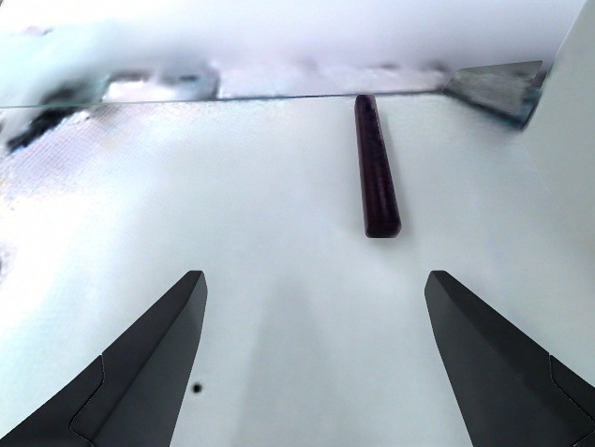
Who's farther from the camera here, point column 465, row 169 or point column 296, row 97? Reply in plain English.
That would be point column 296, row 97.
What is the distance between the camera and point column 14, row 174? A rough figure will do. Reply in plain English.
16 centimetres, roughly.
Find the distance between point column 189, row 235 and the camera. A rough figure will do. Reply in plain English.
Around 15 centimetres.
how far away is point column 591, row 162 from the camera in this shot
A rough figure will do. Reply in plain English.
I'd say 13 centimetres.
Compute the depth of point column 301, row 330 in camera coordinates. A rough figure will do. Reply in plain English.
Looks like 13 centimetres.
